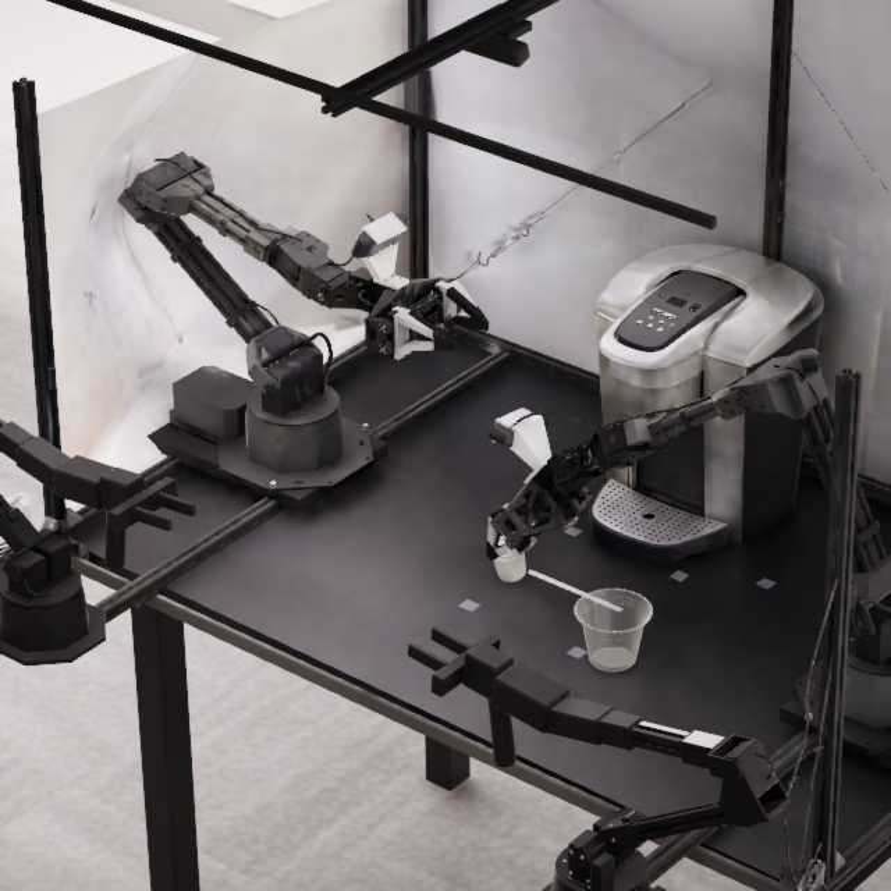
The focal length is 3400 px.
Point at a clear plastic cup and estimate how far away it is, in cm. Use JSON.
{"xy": [602, 624], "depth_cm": 418.0}
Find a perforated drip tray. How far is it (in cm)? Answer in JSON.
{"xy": [627, 508], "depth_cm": 440.6}
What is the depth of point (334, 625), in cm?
424.0
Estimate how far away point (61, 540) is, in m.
4.145
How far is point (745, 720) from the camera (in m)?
4.057
